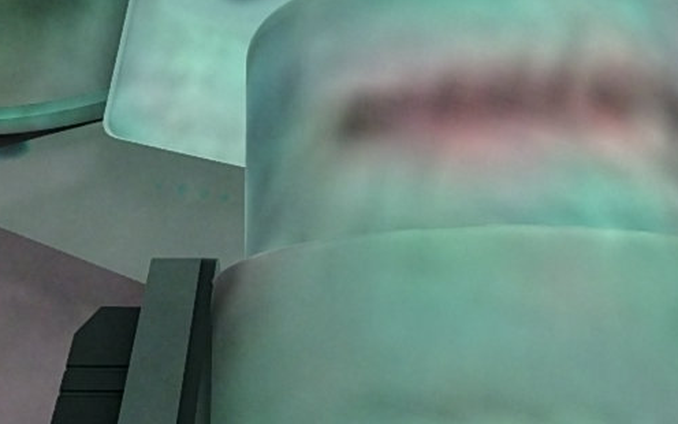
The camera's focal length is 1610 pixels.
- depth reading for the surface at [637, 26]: 6in
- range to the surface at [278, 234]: 6in
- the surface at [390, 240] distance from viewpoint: 5in
